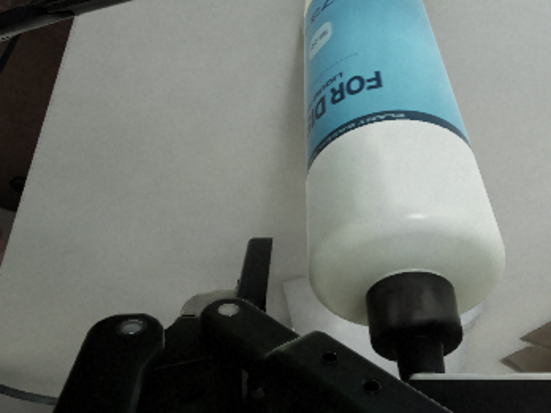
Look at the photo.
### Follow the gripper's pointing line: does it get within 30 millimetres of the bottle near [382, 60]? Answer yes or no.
No.

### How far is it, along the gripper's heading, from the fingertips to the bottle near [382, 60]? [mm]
45 millimetres.

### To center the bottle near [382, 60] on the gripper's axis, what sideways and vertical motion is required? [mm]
4 millimetres left, 54 millimetres up.

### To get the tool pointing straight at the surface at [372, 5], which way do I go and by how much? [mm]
3 millimetres left, 74 millimetres up.

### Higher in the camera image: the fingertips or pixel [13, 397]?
The fingertips.

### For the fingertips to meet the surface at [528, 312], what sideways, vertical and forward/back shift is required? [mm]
185 millimetres right, 208 millimetres down, 300 millimetres forward.

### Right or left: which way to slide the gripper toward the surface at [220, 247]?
Left.

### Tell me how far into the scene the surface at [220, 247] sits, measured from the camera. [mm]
442 millimetres.

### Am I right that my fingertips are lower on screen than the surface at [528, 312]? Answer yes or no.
No.

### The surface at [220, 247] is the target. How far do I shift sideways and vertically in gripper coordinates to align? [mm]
99 millimetres left, 114 millimetres down.

